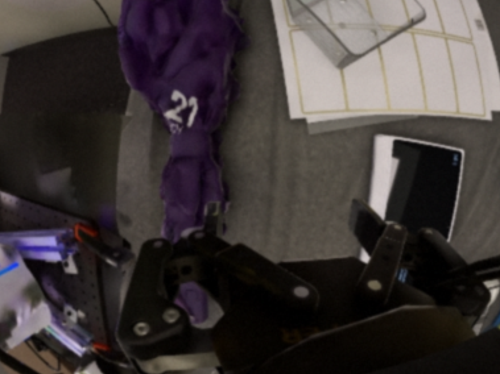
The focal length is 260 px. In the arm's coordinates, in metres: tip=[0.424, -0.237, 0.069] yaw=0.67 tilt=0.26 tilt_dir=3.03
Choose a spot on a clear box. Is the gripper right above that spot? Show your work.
Clear box: at (356, 24)
Spot straight below the gripper: (285, 181)
Offset right in the picture ≈ 0.083 m
Offset up in the picture ≈ 0.187 m
Picture right, in the arm's axes = (cos(yaw), sin(yaw)) = (cos(0.67), sin(0.67)) = (0.784, 0.621)
Picture up, in the arm's axes = (-sin(yaw), cos(yaw)) = (-0.621, 0.784)
Move = offset right × picture right + offset up × picture up = 0.083 × (0.784, 0.621) + 0.187 × (-0.621, 0.784) = (-0.051, 0.198) m
Target = tip + move = (0.424, -0.237) + (-0.051, 0.198) = (0.373, -0.039) m
Distance to move = √((-0.051)² + 0.198²) = 0.204 m
Lined up (within 0.02 m)? 0.204 ≥ 0.02, so no
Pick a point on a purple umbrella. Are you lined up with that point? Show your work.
Purple umbrella: at (189, 48)
Spot straight below the gripper: (285, 181)
Offset right in the picture ≈ -0.083 m
Offset up in the picture ≈ 0.135 m
Picture right, in the arm's axes = (cos(yaw), sin(yaw)) = (cos(0.67), sin(0.67)) = (0.784, 0.621)
Picture up, in the arm's axes = (-sin(yaw), cos(yaw)) = (-0.621, 0.784)
Move = offset right × picture right + offset up × picture up = -0.083 × (0.784, 0.621) + 0.135 × (-0.621, 0.784) = (-0.149, 0.054) m
Target = tip + move = (0.424, -0.237) + (-0.149, 0.054) = (0.275, -0.183) m
Distance to move = √((-0.149)² + 0.054²) = 0.158 m
Lined up (within 0.02 m)? 0.158 ≥ 0.02, so no
